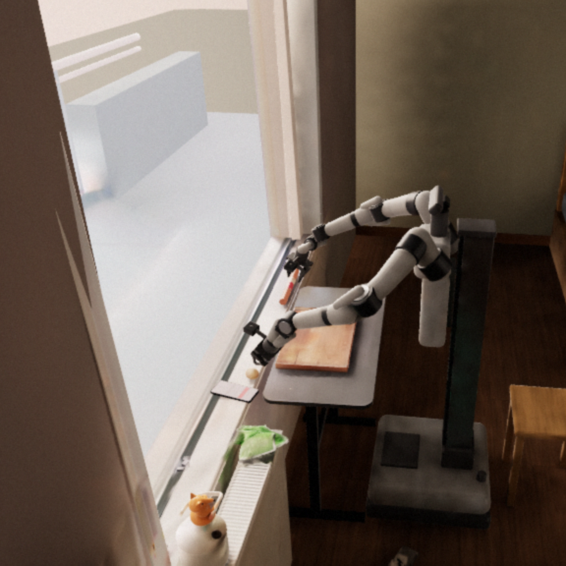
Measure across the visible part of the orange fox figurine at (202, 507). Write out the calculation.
Real size ≈ 7.4 cm
Endpoints: (202, 495), (202, 525)
Size in the image = 525 − 495 = 30 px
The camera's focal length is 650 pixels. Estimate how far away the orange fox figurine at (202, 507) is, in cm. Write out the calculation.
Distance = focal length × real size ÷ size in the image = 650 × 7.4 ÷ 30 = 160.3 cm
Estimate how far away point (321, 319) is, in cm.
200.7
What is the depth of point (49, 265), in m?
1.03
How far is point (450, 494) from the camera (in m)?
2.50
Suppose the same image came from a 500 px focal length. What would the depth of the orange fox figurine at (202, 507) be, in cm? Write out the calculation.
Distance = focal length × real size ÷ size in the image = 500 × 7.4 ÷ 30 = 123.3 cm
